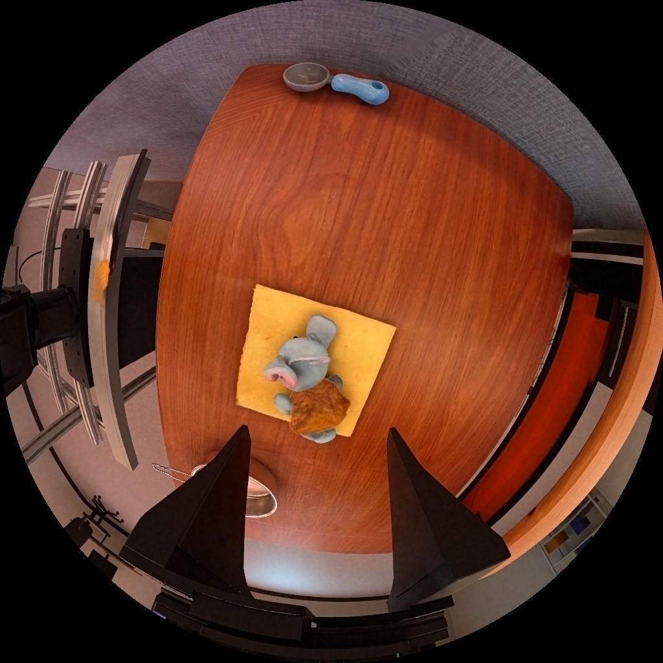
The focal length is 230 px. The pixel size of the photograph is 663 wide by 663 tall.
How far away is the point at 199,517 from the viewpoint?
0.163ft

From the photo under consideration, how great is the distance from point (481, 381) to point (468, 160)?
0.197m

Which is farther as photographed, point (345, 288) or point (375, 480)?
point (375, 480)

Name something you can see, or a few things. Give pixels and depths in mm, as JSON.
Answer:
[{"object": "scoop", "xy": [298, 81], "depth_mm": 106}]

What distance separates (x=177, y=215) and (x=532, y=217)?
31.6 centimetres

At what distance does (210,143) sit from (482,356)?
11.72 inches

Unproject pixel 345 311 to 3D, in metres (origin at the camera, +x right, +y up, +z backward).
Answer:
(0.010, 0.014, -0.157)

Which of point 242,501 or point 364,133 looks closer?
point 242,501

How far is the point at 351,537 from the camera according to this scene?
0.254 m

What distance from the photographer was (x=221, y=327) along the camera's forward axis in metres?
0.165

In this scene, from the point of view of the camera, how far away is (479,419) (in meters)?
0.192

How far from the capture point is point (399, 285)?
0.517 ft

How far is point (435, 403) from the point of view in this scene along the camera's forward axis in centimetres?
18.4

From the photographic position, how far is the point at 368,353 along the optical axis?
165 mm

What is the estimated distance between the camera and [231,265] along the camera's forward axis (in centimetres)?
15.3

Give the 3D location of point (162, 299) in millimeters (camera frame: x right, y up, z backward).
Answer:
(-145, 28, -158)

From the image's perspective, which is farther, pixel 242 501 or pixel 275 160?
pixel 275 160

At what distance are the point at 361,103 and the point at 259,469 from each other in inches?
13.39
